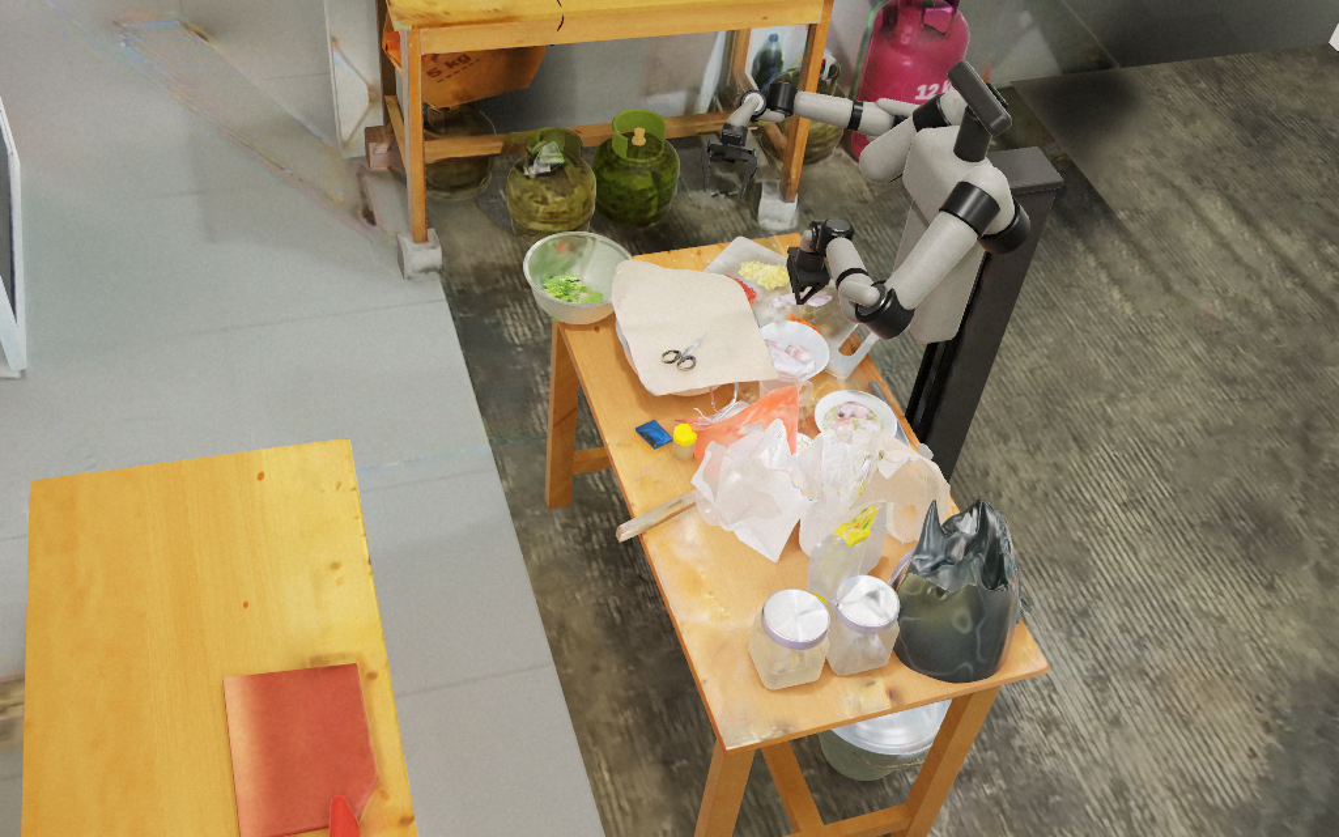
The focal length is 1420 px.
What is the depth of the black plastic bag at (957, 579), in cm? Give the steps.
Real span ≈ 28.7 cm
Opposite edges: (953, 515), (966, 682)
Span in the image = sqrt((966 - 953)^2 + (682 - 515)^2) = 168 px
Distance from the camera = focal length * real span / span in the image = 1420 * 28.7 / 168 = 242.6 cm
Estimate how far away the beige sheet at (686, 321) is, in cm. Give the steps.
Real span ≈ 27.4 cm
Opposite edges: (622, 330), (753, 312)
Span in the image = sqrt((753 - 622)^2 + (330 - 312)^2) = 132 px
Distance from the camera = focal length * real span / span in the image = 1420 * 27.4 / 132 = 294.8 cm
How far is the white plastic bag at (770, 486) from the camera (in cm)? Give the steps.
Real span ≈ 21.5 cm
Opposite edges: (706, 449), (807, 507)
Span in the image = sqrt((807 - 706)^2 + (507 - 449)^2) = 116 px
Distance from the camera = focal length * real span / span in the image = 1420 * 21.5 / 116 = 263.2 cm
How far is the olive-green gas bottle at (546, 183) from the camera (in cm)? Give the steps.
Real span ≈ 26.2 cm
Opposite edges: (507, 194), (593, 172)
Span in the image = sqrt((593 - 507)^2 + (194 - 172)^2) = 89 px
Distance from the camera = focal length * real span / span in the image = 1420 * 26.2 / 89 = 418.0 cm
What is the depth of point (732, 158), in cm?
299.4
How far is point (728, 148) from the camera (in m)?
2.982
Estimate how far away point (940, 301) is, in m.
2.730
